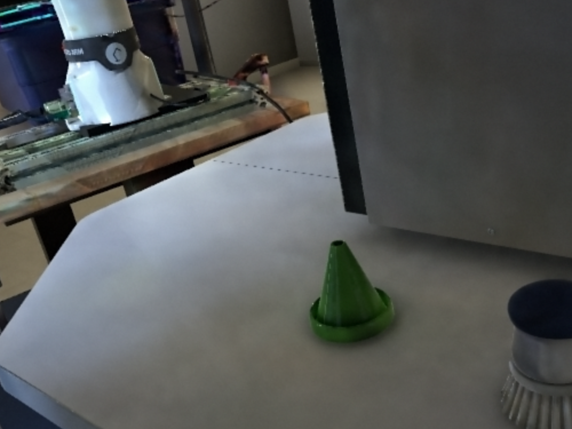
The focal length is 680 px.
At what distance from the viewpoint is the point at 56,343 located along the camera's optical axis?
0.620 m

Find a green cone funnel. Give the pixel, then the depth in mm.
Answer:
(357,306), 528 mm

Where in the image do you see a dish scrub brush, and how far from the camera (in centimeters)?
(541, 370), 38.4 centimeters

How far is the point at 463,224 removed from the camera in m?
0.590

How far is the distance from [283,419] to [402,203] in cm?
25.2

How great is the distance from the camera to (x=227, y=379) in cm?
51.7

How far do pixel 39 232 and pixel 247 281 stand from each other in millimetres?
1628

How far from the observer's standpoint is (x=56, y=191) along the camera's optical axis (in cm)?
105.4

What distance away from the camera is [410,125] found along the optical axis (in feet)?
1.930

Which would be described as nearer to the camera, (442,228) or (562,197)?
(562,197)

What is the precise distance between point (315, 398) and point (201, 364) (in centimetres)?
11.1

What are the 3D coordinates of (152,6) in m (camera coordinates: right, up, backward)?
(-0.275, 0.433, -1.456)

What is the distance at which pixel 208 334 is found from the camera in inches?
22.91

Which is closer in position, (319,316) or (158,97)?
(319,316)

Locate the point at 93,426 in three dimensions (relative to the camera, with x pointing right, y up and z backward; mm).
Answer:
(-139, -153, -500)

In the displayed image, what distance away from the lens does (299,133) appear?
1.103 meters

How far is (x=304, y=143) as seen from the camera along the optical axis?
104.5 centimetres

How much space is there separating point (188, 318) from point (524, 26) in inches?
14.56

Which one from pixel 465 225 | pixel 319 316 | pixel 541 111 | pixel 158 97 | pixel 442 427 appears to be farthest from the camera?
pixel 158 97
